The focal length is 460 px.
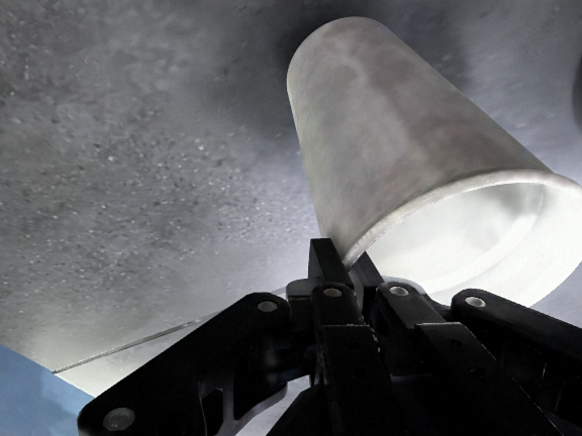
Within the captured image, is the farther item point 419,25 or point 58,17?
point 419,25

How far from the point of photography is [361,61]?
203 millimetres

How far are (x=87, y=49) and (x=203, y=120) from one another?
0.079 metres

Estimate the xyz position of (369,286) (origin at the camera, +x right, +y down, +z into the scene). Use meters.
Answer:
(0.022, 0.020, 0.136)

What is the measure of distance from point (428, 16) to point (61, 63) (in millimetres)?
211

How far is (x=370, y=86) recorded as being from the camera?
0.187 metres

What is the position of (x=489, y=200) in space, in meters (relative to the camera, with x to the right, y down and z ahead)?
(0.083, -0.007, 0.202)

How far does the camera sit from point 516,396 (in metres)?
0.086

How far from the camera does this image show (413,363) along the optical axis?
10.6 cm

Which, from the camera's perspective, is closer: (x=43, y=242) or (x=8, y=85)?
(x=8, y=85)

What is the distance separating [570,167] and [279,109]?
0.794 ft

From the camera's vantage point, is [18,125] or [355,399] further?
[18,125]

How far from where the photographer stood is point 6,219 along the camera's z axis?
32.5cm

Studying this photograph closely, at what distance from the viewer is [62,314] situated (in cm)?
41.5

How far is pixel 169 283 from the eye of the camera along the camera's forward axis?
0.407 m

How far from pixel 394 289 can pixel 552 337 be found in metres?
0.037

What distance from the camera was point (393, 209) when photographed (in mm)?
141
